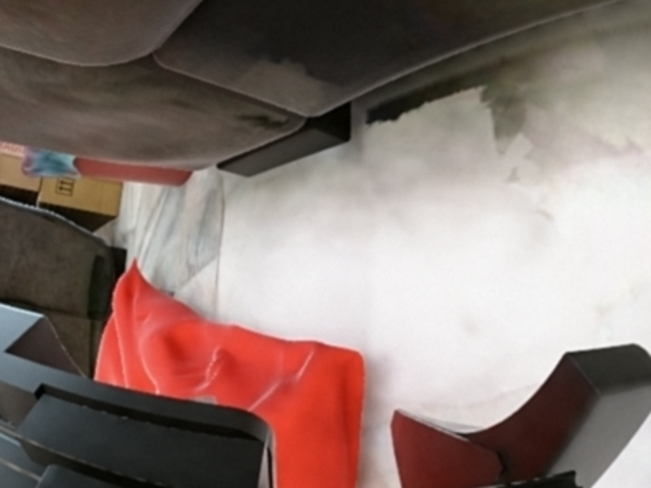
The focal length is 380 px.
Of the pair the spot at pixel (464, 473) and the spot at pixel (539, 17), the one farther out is the spot at pixel (539, 17).
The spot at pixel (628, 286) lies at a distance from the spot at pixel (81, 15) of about 32 cm.
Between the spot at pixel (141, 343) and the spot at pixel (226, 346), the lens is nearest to the spot at pixel (226, 346).
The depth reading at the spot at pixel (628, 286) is 18 cm.
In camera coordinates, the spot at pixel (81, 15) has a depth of 12 cm.
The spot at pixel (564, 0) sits 15 cm from the camera.
